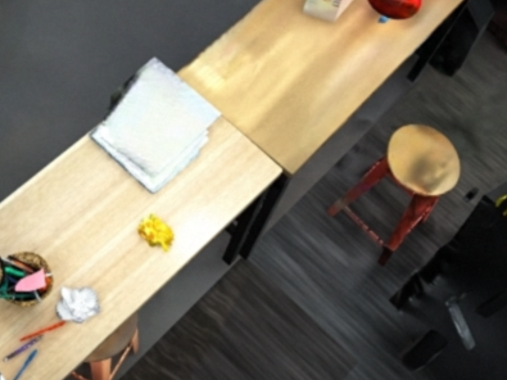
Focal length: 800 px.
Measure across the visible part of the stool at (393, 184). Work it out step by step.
Actual size ≈ 37.3 cm
Edges: (372, 165), (428, 214)
Apparent size = √((428 - 372)² + (214 - 165)²) = 74 px
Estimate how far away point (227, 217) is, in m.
2.837
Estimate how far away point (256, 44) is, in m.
3.191
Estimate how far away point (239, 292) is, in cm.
373.8
